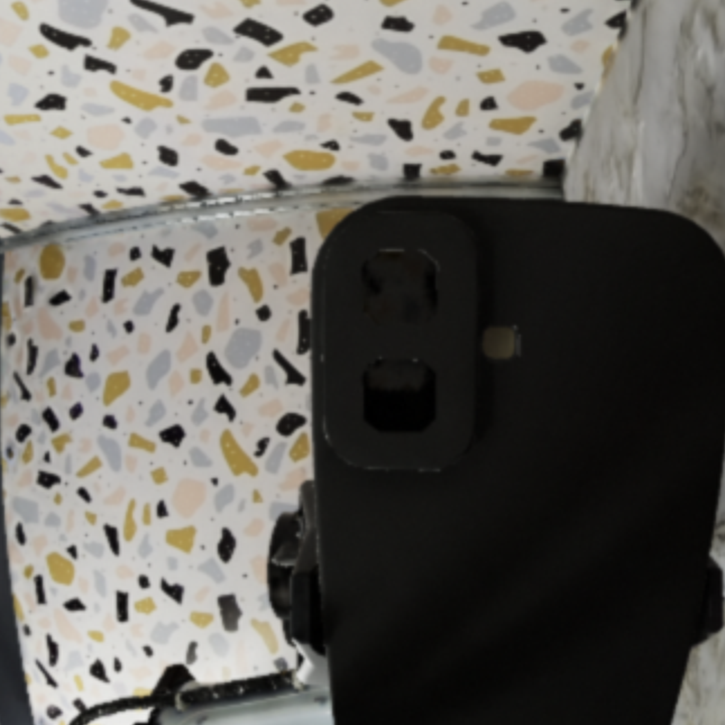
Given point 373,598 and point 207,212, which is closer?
point 373,598

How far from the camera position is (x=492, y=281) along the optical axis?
0.293 ft

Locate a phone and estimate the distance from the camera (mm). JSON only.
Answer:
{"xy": [411, 286], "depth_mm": 90}

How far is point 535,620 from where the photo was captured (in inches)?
3.65

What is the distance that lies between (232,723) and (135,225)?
2.381 ft

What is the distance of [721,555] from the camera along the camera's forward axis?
25.2 centimetres

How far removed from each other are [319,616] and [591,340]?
7.5 centimetres

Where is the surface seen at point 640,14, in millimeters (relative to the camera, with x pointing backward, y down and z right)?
(-349, -285, 207)

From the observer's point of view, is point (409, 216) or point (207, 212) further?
point (207, 212)

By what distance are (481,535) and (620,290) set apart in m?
0.05

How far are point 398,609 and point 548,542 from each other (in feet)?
0.10

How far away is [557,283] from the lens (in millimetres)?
88

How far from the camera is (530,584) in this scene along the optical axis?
92mm

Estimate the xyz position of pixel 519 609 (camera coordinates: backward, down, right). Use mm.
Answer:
(-93, 45, 28)

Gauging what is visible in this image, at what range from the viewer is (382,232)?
3.51 inches

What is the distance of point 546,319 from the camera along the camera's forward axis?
88mm

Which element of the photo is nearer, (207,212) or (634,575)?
(634,575)

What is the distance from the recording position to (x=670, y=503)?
87 millimetres
